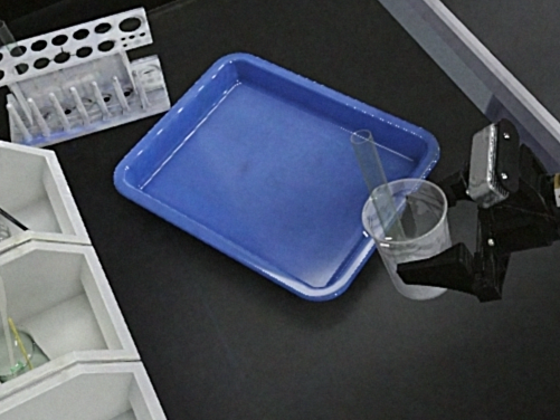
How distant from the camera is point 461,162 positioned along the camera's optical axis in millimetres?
979

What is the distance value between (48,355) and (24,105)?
36.5 centimetres

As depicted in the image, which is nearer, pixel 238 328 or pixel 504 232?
pixel 504 232

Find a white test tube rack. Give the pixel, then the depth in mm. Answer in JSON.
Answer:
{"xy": [25, 105], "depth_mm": 1061}

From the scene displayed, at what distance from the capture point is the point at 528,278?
0.879 m

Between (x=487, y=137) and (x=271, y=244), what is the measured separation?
1.186 feet

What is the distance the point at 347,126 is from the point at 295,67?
13.7 cm

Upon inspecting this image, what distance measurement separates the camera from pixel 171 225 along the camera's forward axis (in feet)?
3.176

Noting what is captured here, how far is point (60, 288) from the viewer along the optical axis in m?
0.895

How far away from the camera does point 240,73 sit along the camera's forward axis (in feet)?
3.554

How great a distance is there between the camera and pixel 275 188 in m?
0.981

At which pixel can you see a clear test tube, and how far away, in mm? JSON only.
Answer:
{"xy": [366, 149], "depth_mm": 675}

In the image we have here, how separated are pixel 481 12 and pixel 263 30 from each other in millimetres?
314

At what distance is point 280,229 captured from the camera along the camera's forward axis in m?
0.945

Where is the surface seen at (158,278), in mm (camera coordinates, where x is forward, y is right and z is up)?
(926, -146, -82)

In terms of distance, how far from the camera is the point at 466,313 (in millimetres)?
863

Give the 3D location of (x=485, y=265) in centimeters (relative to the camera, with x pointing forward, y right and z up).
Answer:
(65.4, 17.2, -4.6)
